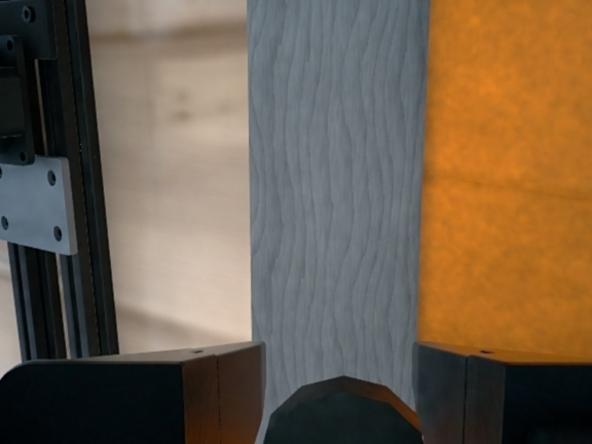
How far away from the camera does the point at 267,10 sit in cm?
23.8

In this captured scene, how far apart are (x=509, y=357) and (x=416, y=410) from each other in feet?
0.182

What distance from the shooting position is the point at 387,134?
217 millimetres

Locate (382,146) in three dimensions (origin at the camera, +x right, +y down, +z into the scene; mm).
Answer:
(23, -20, 219)

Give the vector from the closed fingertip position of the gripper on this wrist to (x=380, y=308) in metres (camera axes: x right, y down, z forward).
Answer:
(0.013, -0.007, 0.033)

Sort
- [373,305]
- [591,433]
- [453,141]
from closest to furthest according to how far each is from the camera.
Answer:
[591,433] → [453,141] → [373,305]

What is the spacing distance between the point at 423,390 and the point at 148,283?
0.280 m

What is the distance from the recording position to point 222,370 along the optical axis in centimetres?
14.8

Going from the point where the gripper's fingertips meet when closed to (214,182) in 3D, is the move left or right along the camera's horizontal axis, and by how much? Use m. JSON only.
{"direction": "left", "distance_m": 0.048}

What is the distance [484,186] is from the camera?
196 mm

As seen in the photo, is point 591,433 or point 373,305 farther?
point 373,305

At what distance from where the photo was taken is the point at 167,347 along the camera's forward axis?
1.424ft

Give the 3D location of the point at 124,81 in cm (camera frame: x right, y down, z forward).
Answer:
(-8.6, -7.1, 41.7)

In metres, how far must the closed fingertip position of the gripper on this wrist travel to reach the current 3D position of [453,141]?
0.058

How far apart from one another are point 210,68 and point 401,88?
0.178 metres

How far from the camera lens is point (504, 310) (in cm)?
19.7

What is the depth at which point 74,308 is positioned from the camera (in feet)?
1.501

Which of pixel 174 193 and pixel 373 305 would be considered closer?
pixel 373 305

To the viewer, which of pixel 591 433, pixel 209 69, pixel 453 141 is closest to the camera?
pixel 591 433

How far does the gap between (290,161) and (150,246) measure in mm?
201

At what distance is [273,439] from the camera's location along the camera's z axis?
107 millimetres

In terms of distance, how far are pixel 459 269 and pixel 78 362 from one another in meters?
0.108

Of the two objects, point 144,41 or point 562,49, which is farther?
point 144,41

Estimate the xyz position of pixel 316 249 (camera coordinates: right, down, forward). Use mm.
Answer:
(6, 8, 242)

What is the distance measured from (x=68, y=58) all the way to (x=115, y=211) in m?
0.082

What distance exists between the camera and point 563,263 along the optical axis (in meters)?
0.184

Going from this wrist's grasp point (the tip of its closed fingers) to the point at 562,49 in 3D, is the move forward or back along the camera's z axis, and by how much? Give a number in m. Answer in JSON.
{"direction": "back", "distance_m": 0.022}
